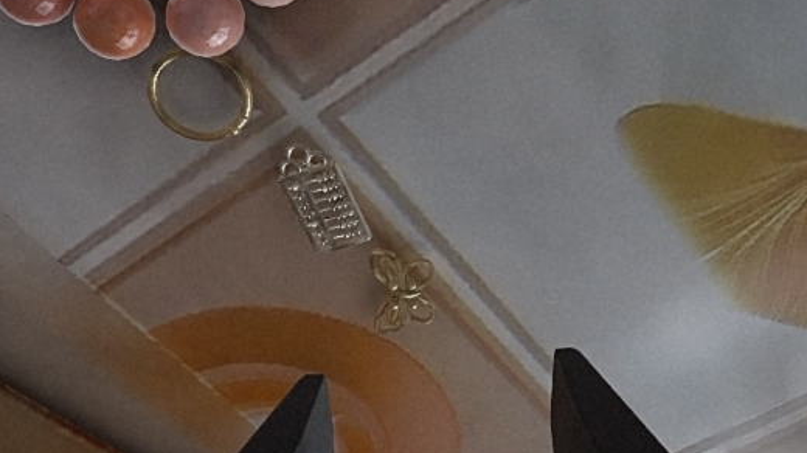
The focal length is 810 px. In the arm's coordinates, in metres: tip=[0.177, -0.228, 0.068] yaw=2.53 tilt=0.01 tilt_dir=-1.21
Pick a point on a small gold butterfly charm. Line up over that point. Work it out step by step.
Small gold butterfly charm: pixel (394, 292)
Spot straight below the gripper: (441, 285)
Offset right in the picture ≈ -0.008 m
Offset up in the picture ≈ 0.001 m
Picture right, in the arm's axes = (cos(yaw), sin(yaw)) = (cos(2.53), sin(2.53)) = (-0.819, 0.574)
Picture up, in the arm's axes = (-sin(yaw), cos(yaw)) = (-0.574, -0.819)
Move = offset right × picture right + offset up × picture up = -0.008 × (-0.819, 0.574) + 0.001 × (-0.574, -0.819) = (0.006, -0.005) m
New position = tip + move = (0.177, -0.228) + (0.006, -0.005) = (0.183, -0.233) m
Distance to move = √(0.006² + (-0.005)²) = 0.008 m
Lined up before moving (within 0.02 m)? 0.008 < 0.02, so yes
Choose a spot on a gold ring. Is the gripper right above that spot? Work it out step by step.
Gold ring: pixel (245, 107)
Spot straight below the gripper: (441, 285)
Offset right in the picture ≈ -0.026 m
Offset up in the picture ≈ 0.034 m
Picture right, in the arm's axes = (cos(yaw), sin(yaw)) = (cos(2.53), sin(2.53)) = (-0.819, 0.574)
Picture up, in the arm's axes = (-sin(yaw), cos(yaw)) = (-0.574, -0.819)
Move = offset right × picture right + offset up × picture up = -0.026 × (-0.819, 0.574) + 0.034 × (-0.574, -0.819) = (0.002, -0.043) m
New position = tip + move = (0.177, -0.228) + (0.002, -0.043) = (0.179, -0.271) m
Distance to move = √(0.002² + (-0.043)²) = 0.043 m
Lined up (within 0.02 m)? 0.043 ≥ 0.02, so no
